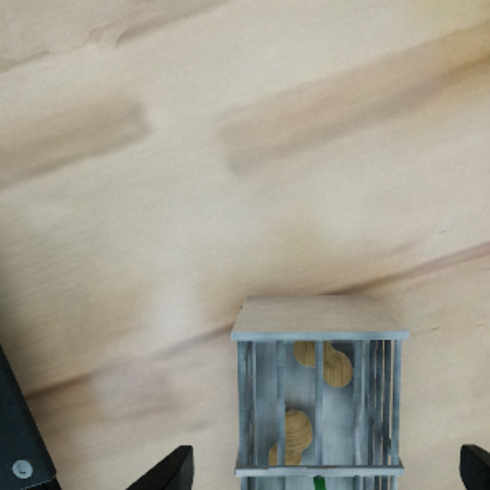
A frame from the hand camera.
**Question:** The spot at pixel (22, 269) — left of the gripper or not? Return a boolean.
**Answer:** True

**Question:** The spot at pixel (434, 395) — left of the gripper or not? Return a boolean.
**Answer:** False

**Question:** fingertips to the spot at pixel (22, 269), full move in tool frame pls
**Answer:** Move 13.4 cm left, 4.7 cm up and 7.2 cm forward.

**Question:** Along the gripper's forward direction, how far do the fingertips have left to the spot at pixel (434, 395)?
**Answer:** Around 7.1 cm forward.

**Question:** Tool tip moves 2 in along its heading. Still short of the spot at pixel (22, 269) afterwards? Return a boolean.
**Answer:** True

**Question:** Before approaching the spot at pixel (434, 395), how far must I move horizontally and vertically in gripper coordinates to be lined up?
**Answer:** Move 6.2 cm right and 1.4 cm down.

